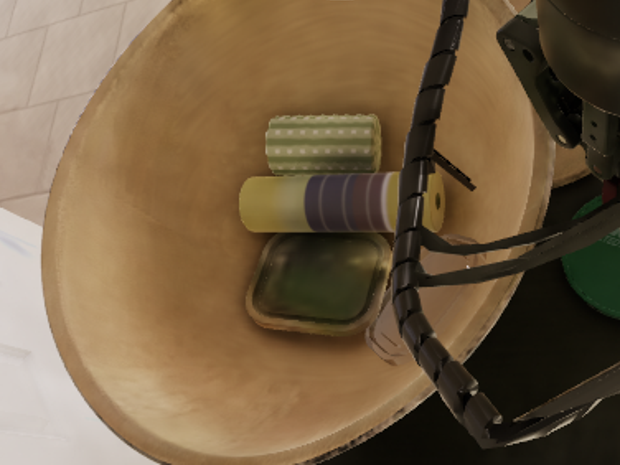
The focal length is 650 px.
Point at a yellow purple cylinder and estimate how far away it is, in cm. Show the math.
Location: (352, 197)
Endpoints: (319, 174), (319, 232)
Apparent size = 232 − 174 = 58 px
Actual size ≈ 4.0 cm
Distance = focal length × actual size ÷ apparent size = 650 × 4.0 ÷ 58 = 44.8 cm
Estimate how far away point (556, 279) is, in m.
0.431
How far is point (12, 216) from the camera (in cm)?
141.5
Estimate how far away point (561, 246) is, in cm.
20.7
